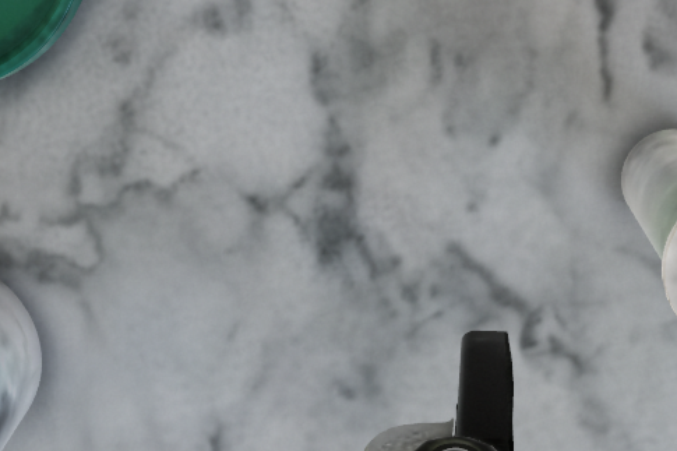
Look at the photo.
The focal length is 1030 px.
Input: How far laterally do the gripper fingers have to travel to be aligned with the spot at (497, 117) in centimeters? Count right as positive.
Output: -2.4
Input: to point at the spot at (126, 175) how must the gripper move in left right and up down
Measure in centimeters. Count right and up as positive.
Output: [-12.8, 0.3]
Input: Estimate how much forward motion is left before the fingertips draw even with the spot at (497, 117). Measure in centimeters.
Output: 12.6
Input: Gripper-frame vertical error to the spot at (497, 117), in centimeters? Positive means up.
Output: 1.9
